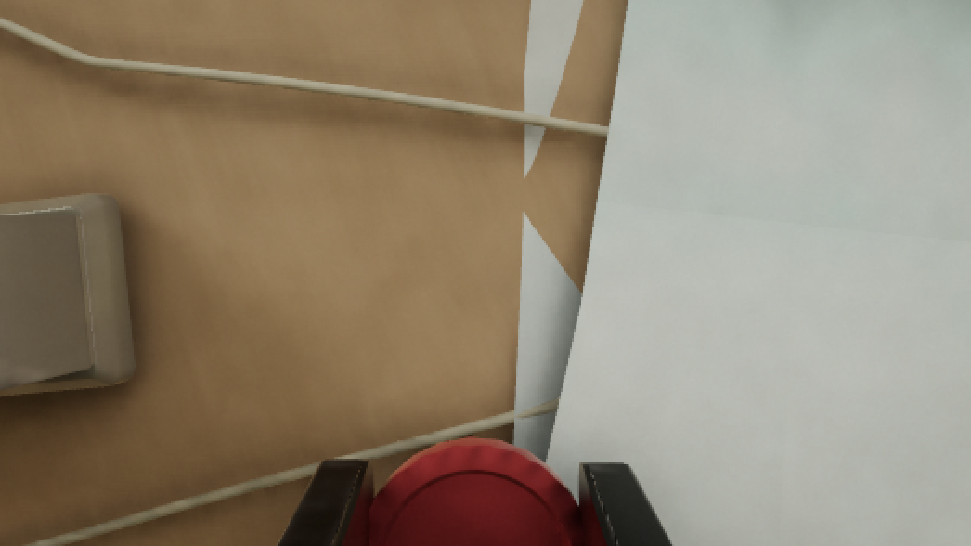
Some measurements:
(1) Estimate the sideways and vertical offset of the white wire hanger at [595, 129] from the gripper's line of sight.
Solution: Right by 0.9 in, up by 2.2 in.
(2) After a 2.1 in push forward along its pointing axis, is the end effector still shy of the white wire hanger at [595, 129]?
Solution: No.
